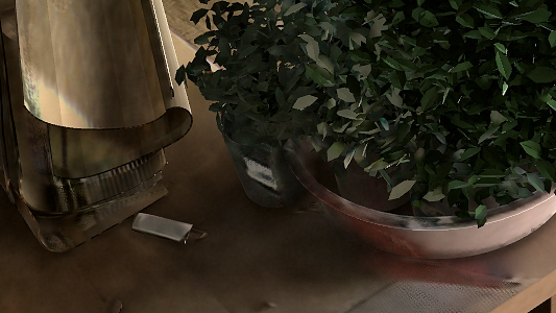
Q1. Give the depth of the small grey rectangular block @ <158, 226> relative to the camera. Tell me briefly.
A1. 1.30 m.

Q2. how far is the small grey rectangular block @ <158, 226> from the spot at <90, 143> in real life
Tell me briefly.
A2. 0.19 m or so.

Q3. The spot at <90, 143> further away than the spot at <307, 86>? (yes/no)
A3. Yes

Q4. At what distance from the camera does the spot at <5, 104> appear? Tell me briefly.
A4. Estimated at 1.47 m.

